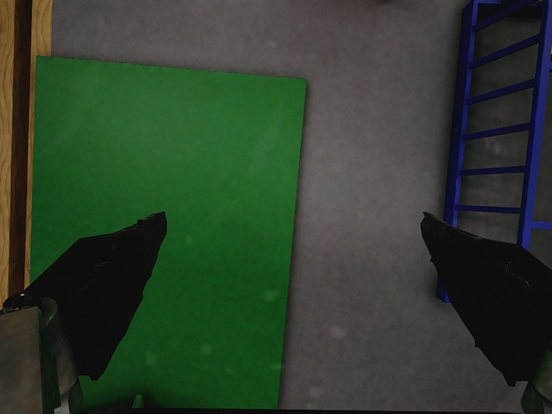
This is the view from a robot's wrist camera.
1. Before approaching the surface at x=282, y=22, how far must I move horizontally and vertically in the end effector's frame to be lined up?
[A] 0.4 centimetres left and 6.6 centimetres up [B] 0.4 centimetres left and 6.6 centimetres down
A
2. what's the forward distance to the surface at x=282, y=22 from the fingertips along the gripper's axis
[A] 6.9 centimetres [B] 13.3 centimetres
B
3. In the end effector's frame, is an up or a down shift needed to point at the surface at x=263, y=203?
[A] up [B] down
B
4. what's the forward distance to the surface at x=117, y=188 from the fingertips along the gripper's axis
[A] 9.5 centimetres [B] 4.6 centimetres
A
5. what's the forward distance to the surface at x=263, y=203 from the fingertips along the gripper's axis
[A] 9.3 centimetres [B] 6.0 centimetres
A
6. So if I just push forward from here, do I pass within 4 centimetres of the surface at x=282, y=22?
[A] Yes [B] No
B
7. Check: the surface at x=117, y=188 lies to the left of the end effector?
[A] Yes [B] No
A
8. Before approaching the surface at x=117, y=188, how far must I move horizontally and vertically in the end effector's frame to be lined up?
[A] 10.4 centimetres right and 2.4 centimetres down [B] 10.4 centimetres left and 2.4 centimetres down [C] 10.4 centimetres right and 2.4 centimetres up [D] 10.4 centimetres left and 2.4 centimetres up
B
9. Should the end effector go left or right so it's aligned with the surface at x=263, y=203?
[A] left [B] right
A
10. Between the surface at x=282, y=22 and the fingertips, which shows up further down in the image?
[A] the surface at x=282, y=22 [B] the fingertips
B
